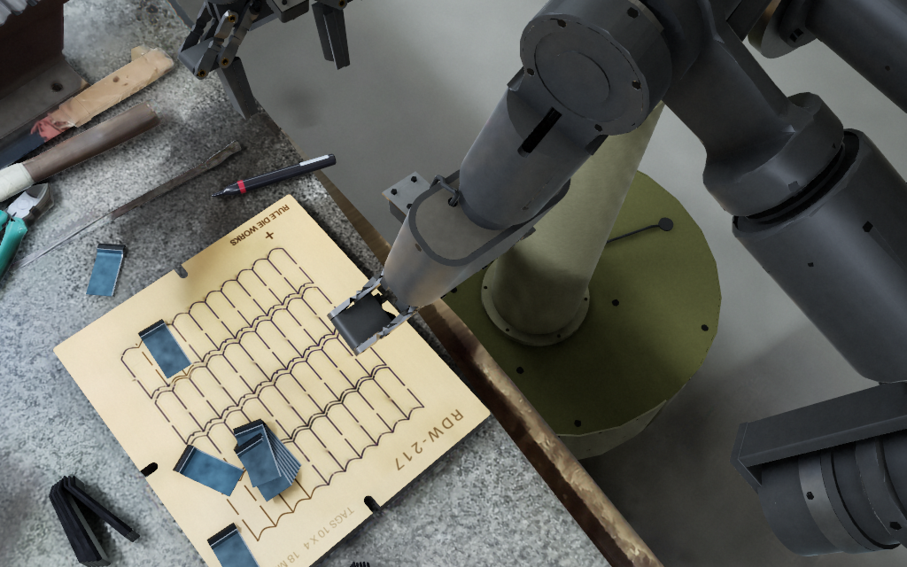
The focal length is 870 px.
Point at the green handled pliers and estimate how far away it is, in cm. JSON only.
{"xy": [25, 217], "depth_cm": 81.2}
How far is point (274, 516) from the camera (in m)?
0.696
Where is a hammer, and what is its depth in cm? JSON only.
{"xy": [96, 144], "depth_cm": 84.2}
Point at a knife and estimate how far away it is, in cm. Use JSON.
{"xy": [158, 62], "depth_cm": 90.4}
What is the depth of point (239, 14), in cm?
65.1
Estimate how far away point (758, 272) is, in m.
2.005
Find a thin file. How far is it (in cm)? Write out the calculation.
Position in the image: (214, 159)
Endpoints: (10, 272), (239, 145)
Size in the image = sqrt((239 - 10)^2 + (272 - 145)^2) = 262 px
Real size: about 24.2 cm
Depth = focal length * real size / size in the image = 870 * 24.2 / 262 = 80.4 cm
